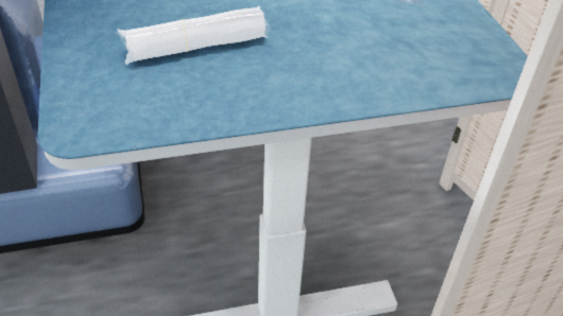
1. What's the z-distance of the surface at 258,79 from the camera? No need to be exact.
From the lens, the surface at 258,79 is about 1.0 m away.
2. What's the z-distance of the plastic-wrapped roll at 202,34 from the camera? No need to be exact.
From the lens, the plastic-wrapped roll at 202,34 is about 1.0 m away.
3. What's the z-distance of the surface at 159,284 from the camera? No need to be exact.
From the lens, the surface at 159,284 is about 1.6 m away.
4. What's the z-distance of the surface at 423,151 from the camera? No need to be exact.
From the lens, the surface at 423,151 is about 1.9 m away.
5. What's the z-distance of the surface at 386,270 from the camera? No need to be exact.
From the lens, the surface at 386,270 is about 1.6 m away.
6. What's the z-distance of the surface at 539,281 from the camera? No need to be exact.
From the lens, the surface at 539,281 is about 1.2 m away.
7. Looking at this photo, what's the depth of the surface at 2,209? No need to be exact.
The surface at 2,209 has a depth from the camera of 1.4 m.
